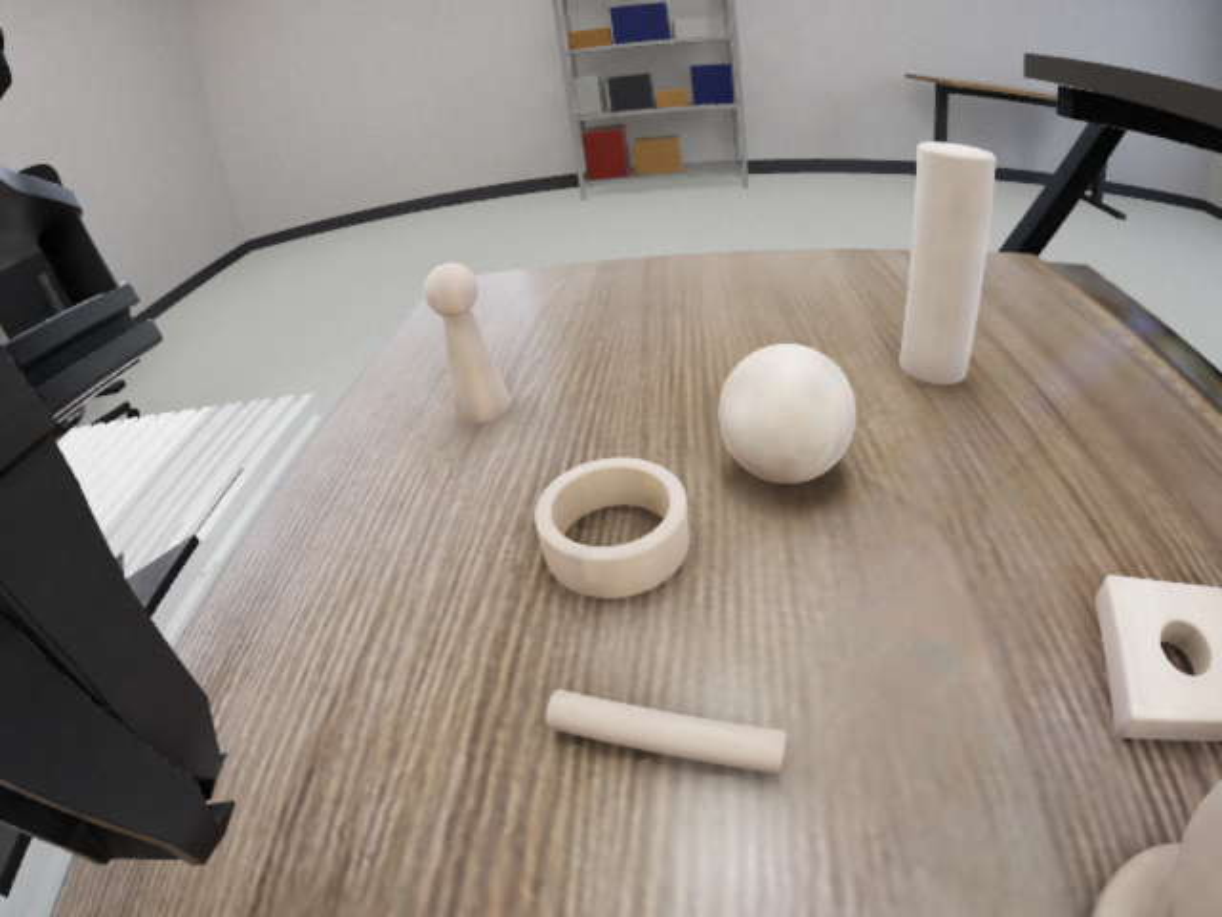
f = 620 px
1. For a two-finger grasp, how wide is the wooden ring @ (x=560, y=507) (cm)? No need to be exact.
4 cm
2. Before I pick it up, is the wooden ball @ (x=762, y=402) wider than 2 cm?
Yes
